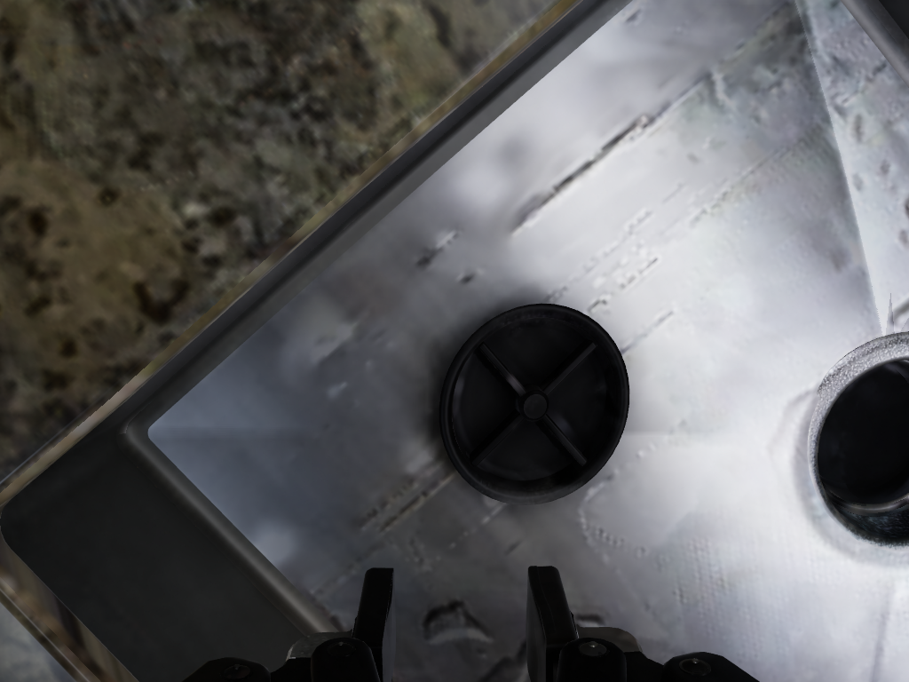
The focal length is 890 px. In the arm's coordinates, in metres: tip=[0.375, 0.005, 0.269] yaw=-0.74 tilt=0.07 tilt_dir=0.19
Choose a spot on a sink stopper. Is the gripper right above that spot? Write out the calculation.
Sink stopper: at (552, 375)
Where the gripper would land: (440, 433)
Gap right in the picture ≈ 0.051 m
Gap up in the picture ≈ 0.025 m
Picture right, in the arm's axes = (cos(yaw), sin(yaw)) = (cos(-0.74), sin(-0.74)) = (0.738, -0.674)
Picture up, in the arm's axes = (-sin(yaw), cos(yaw)) = (0.674, 0.738)
Move = gap right · picture right + gap up · picture up = 0.051 · (0.738, -0.674) + 0.025 · (0.674, 0.738) = (0.054, -0.016) m
Goal = tip + move = (0.375, 0.005) + (0.054, -0.016) = (0.429, -0.011) m
Length of the move = √(0.054² + (-0.016)²) = 0.056 m
Lined up (within 0.02 m)? 0.056 ≥ 0.02, so no
